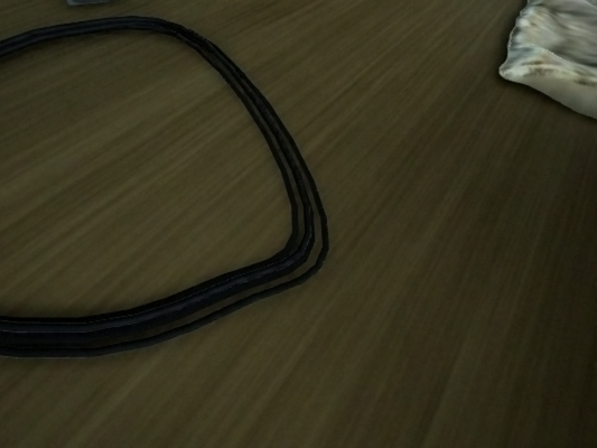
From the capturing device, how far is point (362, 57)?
0.212m

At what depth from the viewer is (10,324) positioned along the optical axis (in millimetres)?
100

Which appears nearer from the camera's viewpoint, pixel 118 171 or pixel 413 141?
pixel 118 171

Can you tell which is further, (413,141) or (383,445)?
(413,141)

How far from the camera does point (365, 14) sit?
23.8 centimetres

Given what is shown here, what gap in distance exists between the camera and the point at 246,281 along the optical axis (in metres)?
0.125

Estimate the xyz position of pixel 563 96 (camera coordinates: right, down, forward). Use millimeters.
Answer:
(218, -105, 229)

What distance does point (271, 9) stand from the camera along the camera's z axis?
0.216 metres

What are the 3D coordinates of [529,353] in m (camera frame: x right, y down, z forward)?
(0.114, 0.064, 0.138)

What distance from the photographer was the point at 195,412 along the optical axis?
103mm

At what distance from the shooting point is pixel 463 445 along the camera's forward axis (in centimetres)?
11.5

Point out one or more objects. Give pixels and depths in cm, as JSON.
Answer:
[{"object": "black looped cord", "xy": [43, 325], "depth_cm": 10.1}]

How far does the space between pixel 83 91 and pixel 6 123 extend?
0.039 meters

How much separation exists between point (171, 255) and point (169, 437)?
0.224 feet

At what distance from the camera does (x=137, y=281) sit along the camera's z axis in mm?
118

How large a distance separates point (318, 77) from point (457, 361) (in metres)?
0.187

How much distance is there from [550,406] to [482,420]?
38 millimetres

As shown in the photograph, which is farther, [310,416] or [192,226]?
[192,226]
